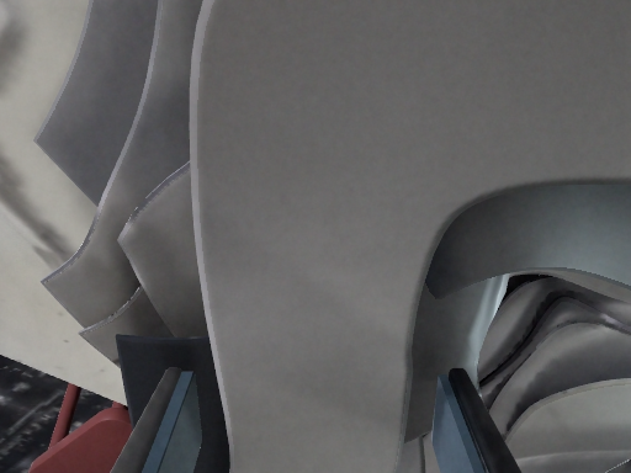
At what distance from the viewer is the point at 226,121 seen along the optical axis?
0.07 metres

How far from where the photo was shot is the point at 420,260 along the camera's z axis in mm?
88

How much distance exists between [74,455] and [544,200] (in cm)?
101.8

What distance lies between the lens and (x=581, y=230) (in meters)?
0.10

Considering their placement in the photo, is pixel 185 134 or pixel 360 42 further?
pixel 185 134

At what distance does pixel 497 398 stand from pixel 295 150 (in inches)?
4.27

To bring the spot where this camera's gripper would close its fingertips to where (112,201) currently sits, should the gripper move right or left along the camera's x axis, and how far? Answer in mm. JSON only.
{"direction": "left", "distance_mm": 57}

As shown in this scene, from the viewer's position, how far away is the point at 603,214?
0.10m

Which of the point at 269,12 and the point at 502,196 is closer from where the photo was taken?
the point at 269,12

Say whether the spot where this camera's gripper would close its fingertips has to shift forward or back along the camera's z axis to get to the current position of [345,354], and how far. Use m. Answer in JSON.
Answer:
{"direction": "back", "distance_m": 0.024}

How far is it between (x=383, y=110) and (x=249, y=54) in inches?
0.78

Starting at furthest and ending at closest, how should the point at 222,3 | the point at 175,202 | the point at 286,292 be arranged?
the point at 175,202
the point at 286,292
the point at 222,3

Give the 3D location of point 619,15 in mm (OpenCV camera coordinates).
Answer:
(38, -27, 61)

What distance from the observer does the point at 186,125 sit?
5.06 inches

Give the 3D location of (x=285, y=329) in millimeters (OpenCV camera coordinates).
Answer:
(-6, 17, 93)

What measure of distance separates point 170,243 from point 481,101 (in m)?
0.09

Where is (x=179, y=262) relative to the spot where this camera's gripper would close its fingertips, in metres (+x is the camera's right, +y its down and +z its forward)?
(-0.036, -0.035, 0.007)

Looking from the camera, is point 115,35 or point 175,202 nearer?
point 175,202

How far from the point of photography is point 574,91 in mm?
68

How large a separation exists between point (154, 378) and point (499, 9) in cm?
12.1

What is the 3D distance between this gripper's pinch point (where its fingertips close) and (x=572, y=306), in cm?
7.0

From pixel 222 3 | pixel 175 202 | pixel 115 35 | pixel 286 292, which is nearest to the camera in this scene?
pixel 222 3

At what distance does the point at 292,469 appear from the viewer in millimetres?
124

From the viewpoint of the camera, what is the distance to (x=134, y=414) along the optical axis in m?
0.15

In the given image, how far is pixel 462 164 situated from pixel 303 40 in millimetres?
31

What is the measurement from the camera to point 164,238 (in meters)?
0.12

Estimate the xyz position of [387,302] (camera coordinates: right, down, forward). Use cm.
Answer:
(1.4, 1.2, 9.3)
